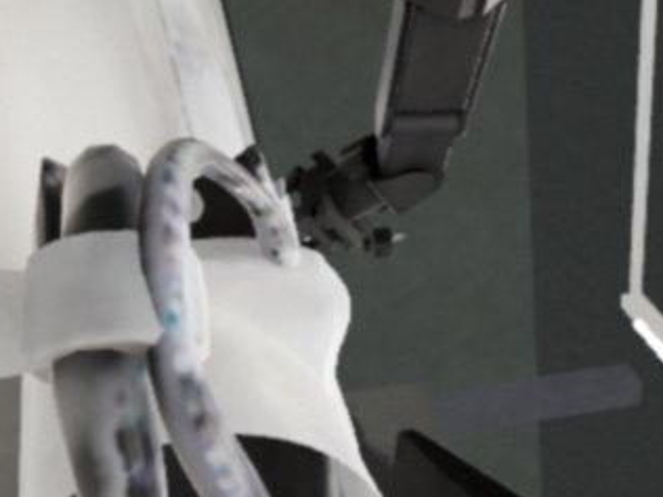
the spot at column 292, row 240 z distance from camera = 18.9 cm
farther from camera (the spot at column 55, row 477 vs the spot at column 114, row 395) = the spot at column 55, row 477
the spot at column 443, row 126 depth beyond the spot at column 164, row 307 = 54.2 cm
the spot at column 36, row 166 z distance from camera = 33.8 cm
the spot at column 63, row 380 depth estimate = 9.5 cm
d(the spot at column 164, row 307, the spot at column 443, row 126) = 56.7 cm
